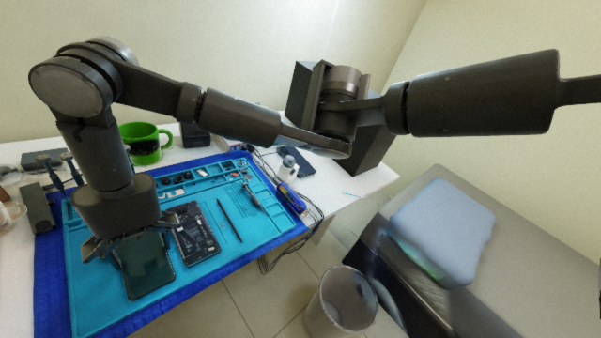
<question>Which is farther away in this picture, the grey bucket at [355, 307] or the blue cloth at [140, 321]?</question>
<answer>The grey bucket</answer>
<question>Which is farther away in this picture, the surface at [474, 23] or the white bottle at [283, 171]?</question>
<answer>The surface at [474, 23]</answer>
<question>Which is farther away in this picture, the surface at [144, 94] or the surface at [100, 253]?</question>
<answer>The surface at [100, 253]</answer>
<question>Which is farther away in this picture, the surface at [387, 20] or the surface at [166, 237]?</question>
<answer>The surface at [387, 20]</answer>
